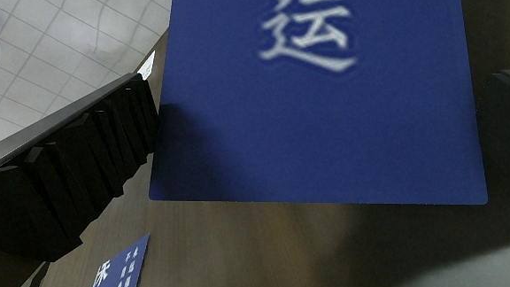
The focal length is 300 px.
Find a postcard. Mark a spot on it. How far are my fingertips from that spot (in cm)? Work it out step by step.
Where the fingertips would meet: pixel (313, 106), depth ≈ 8.6 cm
Postcard: pixel (357, 25), depth ≈ 9.3 cm
Ahead = object depth - fingertip depth = 9.3 - 8.6 = 0.7 cm
Right of the fingertips ≈ 1.4 cm
Down from the fingertips ≈ -2.6 cm
Distance = sqrt(ahead^2 + right^2 + down^2) = sqrt(0.7^2 + 1.4^2 + (-2.6)^2) = 3.0 cm
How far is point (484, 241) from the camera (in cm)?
9.5
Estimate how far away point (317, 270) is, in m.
0.13
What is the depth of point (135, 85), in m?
0.08
